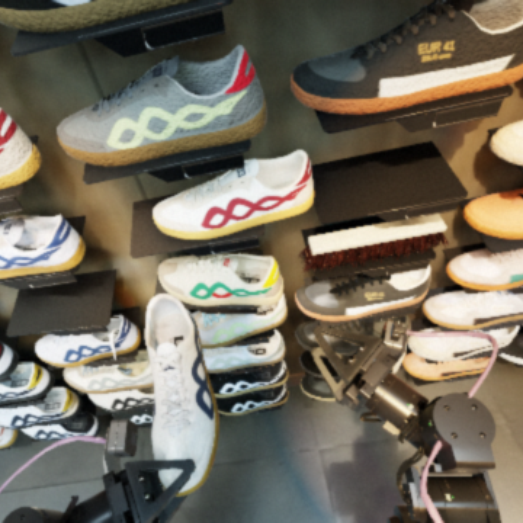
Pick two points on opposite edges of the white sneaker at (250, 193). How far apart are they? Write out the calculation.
Actual size ≈ 24.5 cm
Endpoints: (154, 220), (312, 176)
Size in pixels = √((312 − 154)² + (220 − 176)²) = 164 px
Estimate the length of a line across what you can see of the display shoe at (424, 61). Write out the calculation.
Actual size ≈ 9.4 cm
Endpoints: (414, 14), (433, 99)
Size in pixels = √((433 − 414)² + (99 − 14)²) = 87 px
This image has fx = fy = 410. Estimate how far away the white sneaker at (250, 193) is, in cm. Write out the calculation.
Distance from the camera = focal length × actual size ÷ size in pixels = 410 × 24.5 ÷ 164 = 61.2 cm
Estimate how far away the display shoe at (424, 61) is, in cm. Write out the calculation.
Distance from the camera = focal length × actual size ÷ size in pixels = 410 × 9.4 ÷ 87 = 44.3 cm
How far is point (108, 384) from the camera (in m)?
1.008
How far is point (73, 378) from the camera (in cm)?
103.7
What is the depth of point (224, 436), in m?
1.434
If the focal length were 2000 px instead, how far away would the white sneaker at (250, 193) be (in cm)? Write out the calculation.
Distance from the camera = focal length × actual size ÷ size in pixels = 2000 × 24.5 ÷ 164 = 298.8 cm
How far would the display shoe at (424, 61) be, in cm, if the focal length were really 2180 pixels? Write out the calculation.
Distance from the camera = focal length × actual size ÷ size in pixels = 2180 × 9.4 ÷ 87 = 235.5 cm
